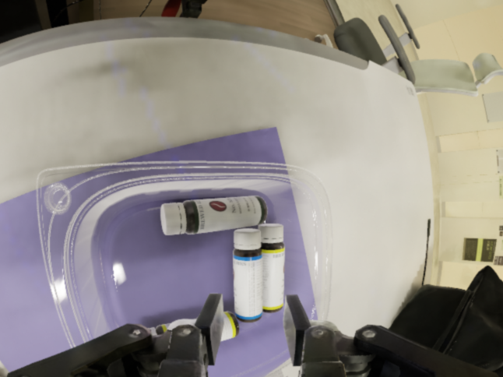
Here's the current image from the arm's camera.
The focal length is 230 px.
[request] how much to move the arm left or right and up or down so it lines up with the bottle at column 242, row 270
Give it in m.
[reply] left 0.008 m, then up 0.006 m
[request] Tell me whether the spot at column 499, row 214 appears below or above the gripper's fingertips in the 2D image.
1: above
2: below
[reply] 1
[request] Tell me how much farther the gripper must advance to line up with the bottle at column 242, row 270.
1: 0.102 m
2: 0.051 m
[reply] 2
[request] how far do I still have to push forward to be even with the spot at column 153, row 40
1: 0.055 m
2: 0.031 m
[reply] 2
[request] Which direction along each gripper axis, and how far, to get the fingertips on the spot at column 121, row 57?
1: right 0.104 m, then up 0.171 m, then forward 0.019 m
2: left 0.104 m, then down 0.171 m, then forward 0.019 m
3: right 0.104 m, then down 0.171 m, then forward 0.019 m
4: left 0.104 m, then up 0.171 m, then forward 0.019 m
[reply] 4
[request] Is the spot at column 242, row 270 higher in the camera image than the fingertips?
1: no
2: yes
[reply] 2
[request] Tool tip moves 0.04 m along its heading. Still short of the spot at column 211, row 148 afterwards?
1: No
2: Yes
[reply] 2
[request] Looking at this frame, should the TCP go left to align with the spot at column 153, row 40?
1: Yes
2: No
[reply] 1
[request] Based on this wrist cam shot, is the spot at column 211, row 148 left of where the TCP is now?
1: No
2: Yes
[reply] 2
